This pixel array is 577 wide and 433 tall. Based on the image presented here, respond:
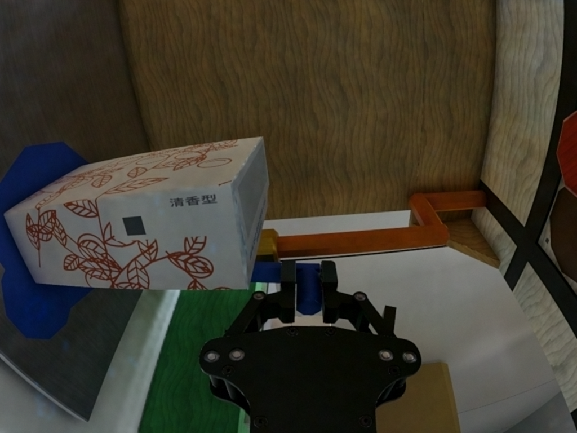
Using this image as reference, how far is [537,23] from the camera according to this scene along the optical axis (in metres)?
0.106

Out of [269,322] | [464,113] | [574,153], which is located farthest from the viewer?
[269,322]

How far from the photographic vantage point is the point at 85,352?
121 millimetres

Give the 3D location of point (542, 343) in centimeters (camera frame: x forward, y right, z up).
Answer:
(13.0, 16.1, -8.0)

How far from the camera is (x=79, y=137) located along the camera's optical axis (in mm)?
131

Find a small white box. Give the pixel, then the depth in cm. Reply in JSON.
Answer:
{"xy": [154, 210], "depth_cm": 7.9}

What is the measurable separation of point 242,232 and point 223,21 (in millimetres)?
153

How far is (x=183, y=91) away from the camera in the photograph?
7.36 inches

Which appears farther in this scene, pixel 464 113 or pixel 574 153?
pixel 464 113

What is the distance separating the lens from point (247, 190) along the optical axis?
9.2 cm

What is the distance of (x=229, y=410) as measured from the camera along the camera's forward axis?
173 mm

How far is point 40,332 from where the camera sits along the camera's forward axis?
9.4 centimetres

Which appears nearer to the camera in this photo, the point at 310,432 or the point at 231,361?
the point at 310,432

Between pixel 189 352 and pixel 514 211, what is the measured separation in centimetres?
26.6

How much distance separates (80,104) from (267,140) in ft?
0.414

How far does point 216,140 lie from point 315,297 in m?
0.129

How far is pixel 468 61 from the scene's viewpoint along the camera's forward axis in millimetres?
165

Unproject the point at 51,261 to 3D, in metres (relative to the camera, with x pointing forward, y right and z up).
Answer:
(0.090, -0.091, -0.017)
